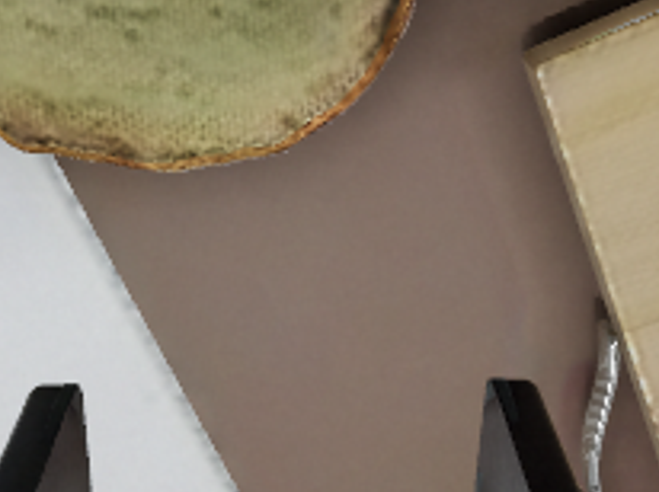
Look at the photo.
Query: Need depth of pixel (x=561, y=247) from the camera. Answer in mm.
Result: 230 mm
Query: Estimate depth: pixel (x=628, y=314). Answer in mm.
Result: 220 mm
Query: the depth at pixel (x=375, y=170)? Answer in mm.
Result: 222 mm
